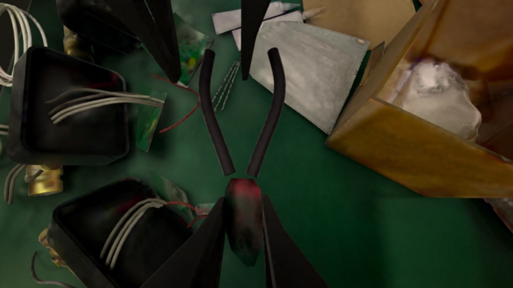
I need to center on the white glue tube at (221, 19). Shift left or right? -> Left, judging by the image.
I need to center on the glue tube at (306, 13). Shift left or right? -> Right, judging by the image.
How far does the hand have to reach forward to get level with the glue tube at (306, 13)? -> I'd say 11.7 in.
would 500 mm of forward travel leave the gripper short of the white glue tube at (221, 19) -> No.
